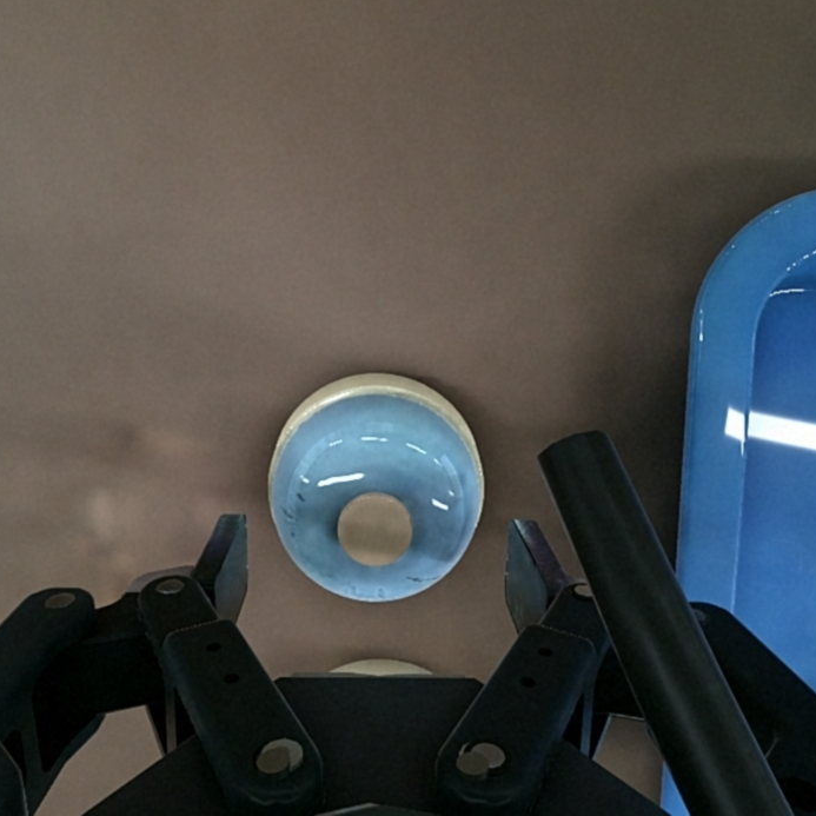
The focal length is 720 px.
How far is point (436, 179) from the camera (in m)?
0.216
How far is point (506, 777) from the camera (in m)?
0.089
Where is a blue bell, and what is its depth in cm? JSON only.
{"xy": [377, 523], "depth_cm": 18.7}
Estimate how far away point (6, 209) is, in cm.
21.9
